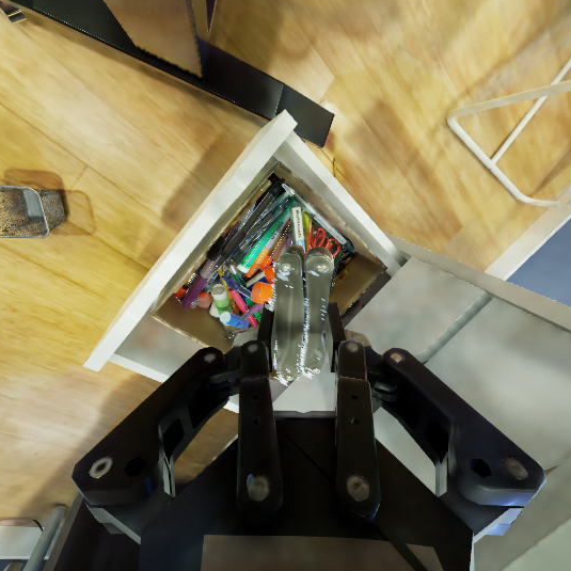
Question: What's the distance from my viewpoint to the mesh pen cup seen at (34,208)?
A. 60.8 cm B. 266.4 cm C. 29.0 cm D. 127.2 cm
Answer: A. 60.8 cm

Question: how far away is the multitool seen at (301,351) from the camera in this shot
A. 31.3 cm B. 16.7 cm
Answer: B. 16.7 cm

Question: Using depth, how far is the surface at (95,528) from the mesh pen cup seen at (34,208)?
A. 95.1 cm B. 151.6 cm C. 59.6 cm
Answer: A. 95.1 cm

